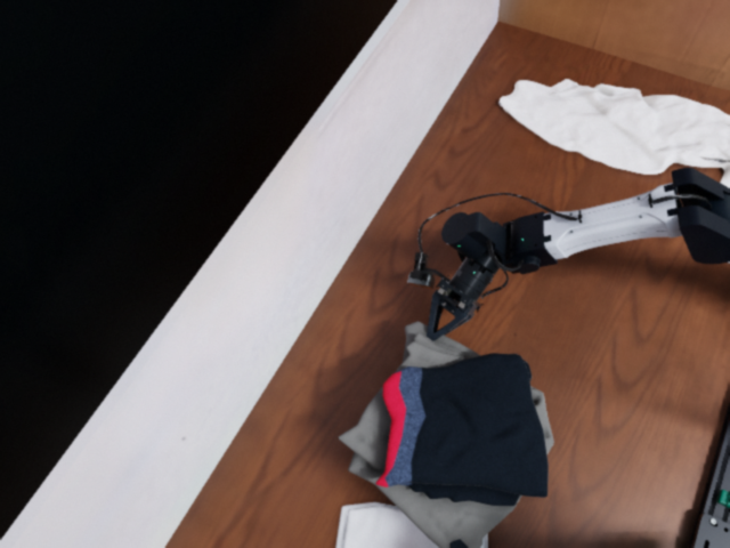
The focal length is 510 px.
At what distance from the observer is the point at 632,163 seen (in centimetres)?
111.6

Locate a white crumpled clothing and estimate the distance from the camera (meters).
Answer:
(639, 121), 1.141 meters

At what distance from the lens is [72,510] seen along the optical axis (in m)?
0.641

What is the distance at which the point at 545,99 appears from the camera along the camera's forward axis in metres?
1.219

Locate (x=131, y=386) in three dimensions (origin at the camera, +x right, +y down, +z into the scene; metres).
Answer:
(-0.293, 0.141, 0.646)

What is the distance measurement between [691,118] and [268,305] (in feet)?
3.272

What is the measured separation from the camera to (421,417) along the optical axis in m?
0.753

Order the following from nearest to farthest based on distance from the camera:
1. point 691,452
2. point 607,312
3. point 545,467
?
point 545,467 < point 691,452 < point 607,312

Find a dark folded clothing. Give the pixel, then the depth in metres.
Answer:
(492, 424), 0.743 metres

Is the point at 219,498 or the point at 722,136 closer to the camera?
the point at 219,498

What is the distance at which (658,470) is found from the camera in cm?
85.6

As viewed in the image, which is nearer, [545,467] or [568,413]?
[545,467]

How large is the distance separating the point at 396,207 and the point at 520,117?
374 mm

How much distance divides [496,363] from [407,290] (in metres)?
0.298

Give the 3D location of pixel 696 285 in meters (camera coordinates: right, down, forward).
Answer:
(0.635, 0.023, 0.986)

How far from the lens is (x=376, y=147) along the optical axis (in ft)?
3.311

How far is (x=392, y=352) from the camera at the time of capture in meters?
1.000

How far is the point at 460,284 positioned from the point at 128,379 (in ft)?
1.715

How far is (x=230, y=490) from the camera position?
3.029ft
